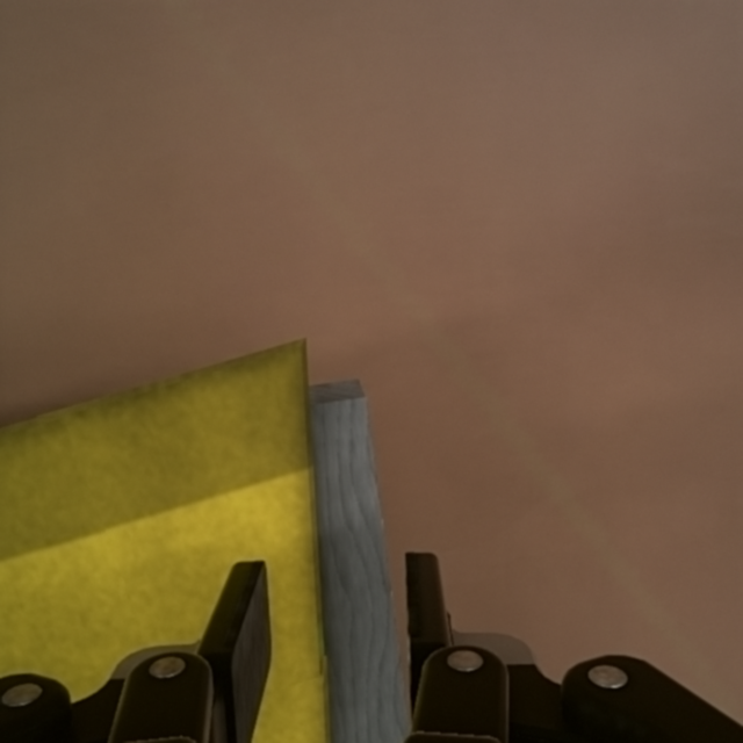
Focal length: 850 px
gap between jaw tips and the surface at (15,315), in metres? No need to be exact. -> 0.16 metres
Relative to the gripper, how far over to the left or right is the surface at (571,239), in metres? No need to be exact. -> 0.07 metres to the right
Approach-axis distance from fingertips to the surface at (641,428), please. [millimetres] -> 133 millimetres
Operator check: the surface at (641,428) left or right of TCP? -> right
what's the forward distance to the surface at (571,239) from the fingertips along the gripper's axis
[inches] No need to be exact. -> 5 inches
